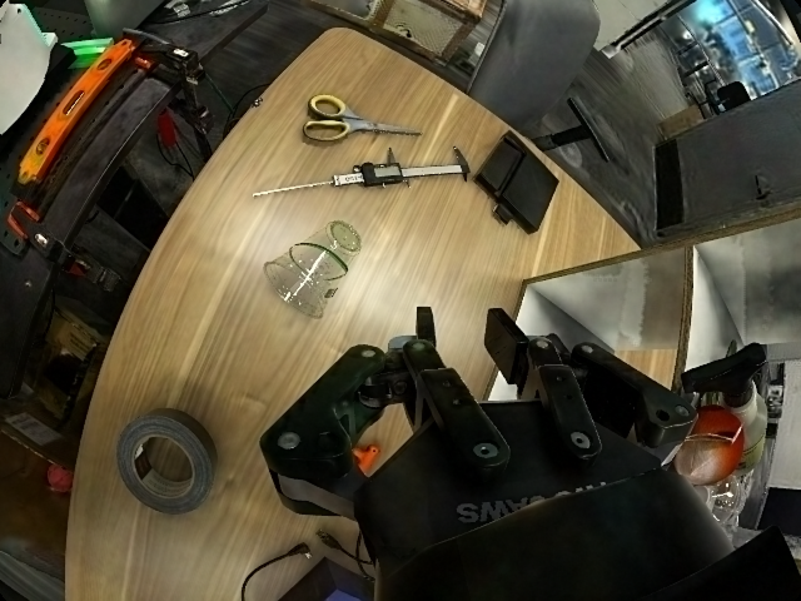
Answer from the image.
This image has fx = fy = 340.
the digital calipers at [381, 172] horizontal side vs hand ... left
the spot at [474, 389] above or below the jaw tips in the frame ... below
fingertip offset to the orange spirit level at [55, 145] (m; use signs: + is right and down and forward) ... [-0.366, -0.145, +0.084]
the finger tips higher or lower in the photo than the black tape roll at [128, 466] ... higher
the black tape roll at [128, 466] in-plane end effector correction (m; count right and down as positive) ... [-0.348, +0.210]
